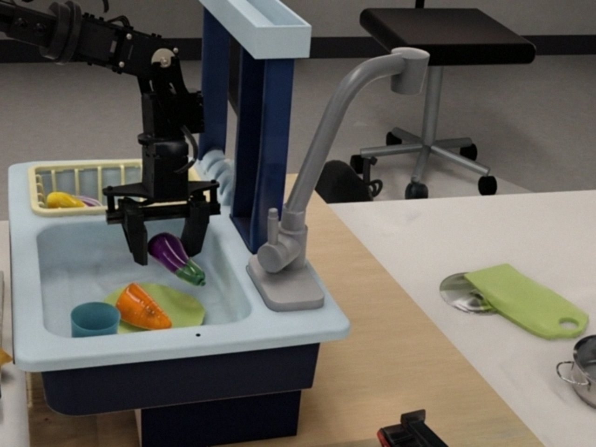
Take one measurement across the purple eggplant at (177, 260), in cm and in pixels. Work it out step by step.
Actual size ≈ 2.3 cm
Edge pixels: (169, 271), (186, 251)
Size in the image = sqrt((186 - 169)^2 + (271 - 251)^2) = 26 px
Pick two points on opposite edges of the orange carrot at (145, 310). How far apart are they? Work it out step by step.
Actual size ≈ 2.6 cm
Edge pixels: (132, 324), (155, 301)
Size in the image = sqrt((155 - 132)^2 + (324 - 301)^2) = 33 px
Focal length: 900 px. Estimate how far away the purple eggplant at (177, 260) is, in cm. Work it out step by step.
Distance from the camera = focal length * actual size / size in the image = 900 * 2.3 / 26 = 79.6 cm
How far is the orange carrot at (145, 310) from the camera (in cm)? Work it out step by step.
Distance from the camera = focal length * actual size / size in the image = 900 * 2.6 / 33 = 70.9 cm
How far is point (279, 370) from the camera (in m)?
0.700
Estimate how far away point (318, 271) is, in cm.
101.4
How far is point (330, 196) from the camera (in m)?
2.709
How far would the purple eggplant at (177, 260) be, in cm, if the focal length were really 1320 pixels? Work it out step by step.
Distance from the camera = focal length * actual size / size in the image = 1320 * 2.3 / 26 = 116.8 cm
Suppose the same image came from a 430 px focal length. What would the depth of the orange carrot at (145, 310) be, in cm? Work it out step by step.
Distance from the camera = focal length * actual size / size in the image = 430 * 2.6 / 33 = 33.9 cm
